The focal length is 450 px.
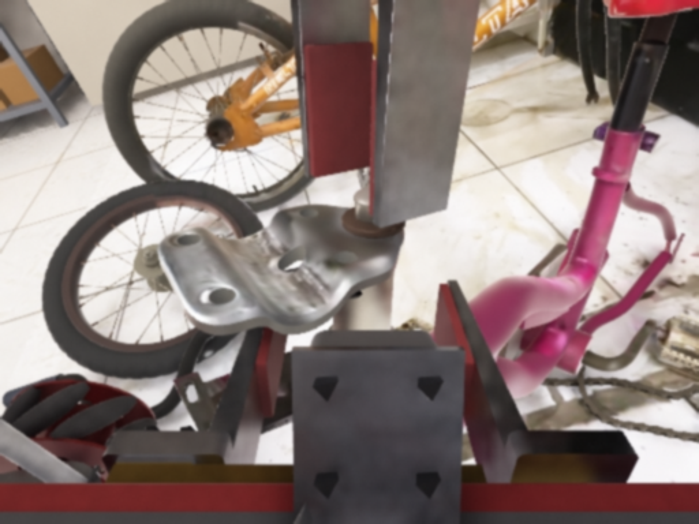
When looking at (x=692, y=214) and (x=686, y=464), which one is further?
(x=692, y=214)

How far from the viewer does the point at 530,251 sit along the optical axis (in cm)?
75.9

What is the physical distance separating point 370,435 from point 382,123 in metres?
0.07

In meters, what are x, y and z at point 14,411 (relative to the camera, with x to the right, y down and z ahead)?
(-0.374, 0.167, 0.504)

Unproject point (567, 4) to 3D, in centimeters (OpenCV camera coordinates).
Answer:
(58.0, -68.6, 120.5)

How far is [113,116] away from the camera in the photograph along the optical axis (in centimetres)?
83.0

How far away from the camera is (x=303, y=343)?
722mm

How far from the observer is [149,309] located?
0.87 metres

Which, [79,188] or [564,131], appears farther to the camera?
[79,188]

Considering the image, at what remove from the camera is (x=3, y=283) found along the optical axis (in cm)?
106.3

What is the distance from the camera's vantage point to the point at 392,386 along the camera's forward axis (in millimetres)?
71

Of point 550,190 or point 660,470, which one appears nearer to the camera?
point 660,470

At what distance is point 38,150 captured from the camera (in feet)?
5.63

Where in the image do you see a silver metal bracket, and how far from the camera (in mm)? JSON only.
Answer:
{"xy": [363, 284], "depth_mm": 128}

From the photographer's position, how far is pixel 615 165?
0.43 metres

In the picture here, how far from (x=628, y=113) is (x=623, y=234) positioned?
40.4cm

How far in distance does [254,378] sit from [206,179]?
118.3cm

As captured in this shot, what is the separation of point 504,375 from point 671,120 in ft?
2.97

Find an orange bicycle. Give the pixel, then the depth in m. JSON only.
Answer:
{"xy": [234, 105], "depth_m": 0.812}
